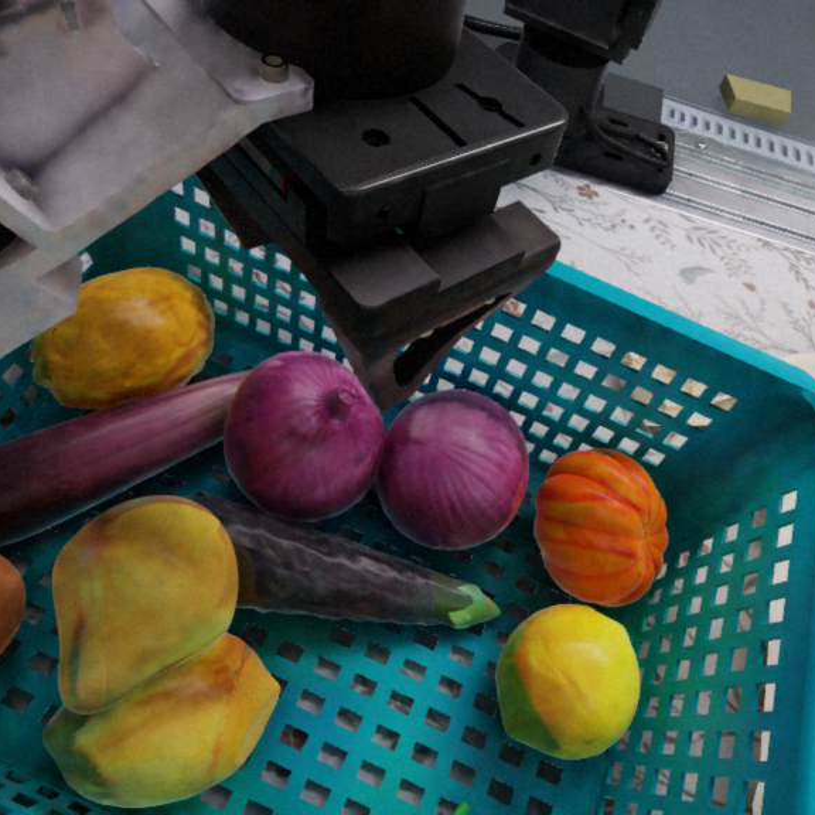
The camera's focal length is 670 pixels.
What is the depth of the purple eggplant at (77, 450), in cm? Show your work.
True size ≈ 3.5 cm
Opposite edges: (66, 421), (98, 503)
Apparent size = √((98 − 66)² + (503 − 421)²) = 88 px
Distance from the camera = focal length × true size ÷ apparent size = 670 × 3.5 ÷ 88 = 26.6 cm
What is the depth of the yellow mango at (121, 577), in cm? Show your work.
True size ≈ 5.3 cm
Opposite edges: (88, 522), (175, 667)
Apparent size = √((175 − 88)² + (667 − 522)²) = 169 px
Distance from the camera = focal length × true size ÷ apparent size = 670 × 5.3 ÷ 169 = 21.0 cm
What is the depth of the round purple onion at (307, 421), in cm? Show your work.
True size ≈ 6.9 cm
Opposite edges: (283, 517), (324, 355)
Apparent size = √((324 − 283)² + (517 − 355)²) = 167 px
Distance from the camera = focal length × true size ÷ apparent size = 670 × 6.9 ÷ 167 = 27.7 cm
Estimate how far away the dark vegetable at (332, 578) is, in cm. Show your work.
True size ≈ 3.2 cm
Opposite edges: (319, 616), (346, 539)
Apparent size = √((346 − 319)² + (616 − 539)²) = 82 px
Distance from the camera = focal length × true size ÷ apparent size = 670 × 3.2 ÷ 82 = 26.1 cm
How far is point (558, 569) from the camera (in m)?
0.28
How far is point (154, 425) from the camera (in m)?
0.28
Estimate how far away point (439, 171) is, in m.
0.13
